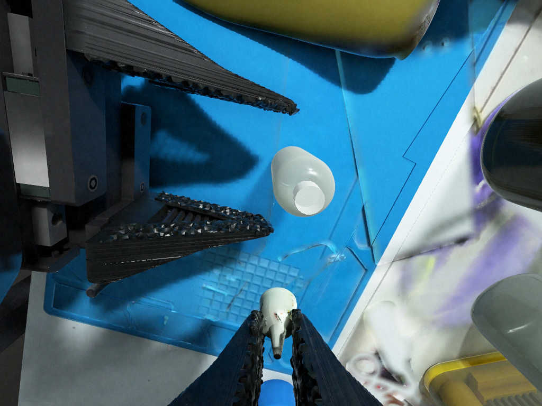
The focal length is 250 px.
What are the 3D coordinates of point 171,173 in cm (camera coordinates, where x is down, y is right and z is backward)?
(-2.0, -6.5, -16.4)

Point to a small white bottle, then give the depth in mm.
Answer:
[298, 196], 90 mm

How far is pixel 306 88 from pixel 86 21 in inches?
4.29

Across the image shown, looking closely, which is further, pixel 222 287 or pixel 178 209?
pixel 222 287

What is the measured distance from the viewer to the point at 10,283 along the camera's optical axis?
0.065 metres

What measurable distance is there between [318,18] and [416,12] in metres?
0.044

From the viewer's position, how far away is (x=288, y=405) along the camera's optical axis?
0.658 feet

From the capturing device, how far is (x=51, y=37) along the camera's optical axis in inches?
2.87

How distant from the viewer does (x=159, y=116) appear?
0.154m

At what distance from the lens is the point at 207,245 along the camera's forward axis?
11.3cm

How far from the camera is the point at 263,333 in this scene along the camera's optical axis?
3.51 inches

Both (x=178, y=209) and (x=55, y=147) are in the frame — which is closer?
(x=55, y=147)

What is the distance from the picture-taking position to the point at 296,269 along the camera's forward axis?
0.186 m

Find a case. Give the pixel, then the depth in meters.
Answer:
(462,362), 0.208 meters

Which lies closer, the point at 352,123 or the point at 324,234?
the point at 352,123

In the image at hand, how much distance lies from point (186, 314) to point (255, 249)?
79 mm

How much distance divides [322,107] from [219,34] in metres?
0.071

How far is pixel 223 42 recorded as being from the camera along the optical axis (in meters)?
0.142

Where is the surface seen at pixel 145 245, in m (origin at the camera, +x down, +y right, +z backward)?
(0.017, -0.051, -0.102)
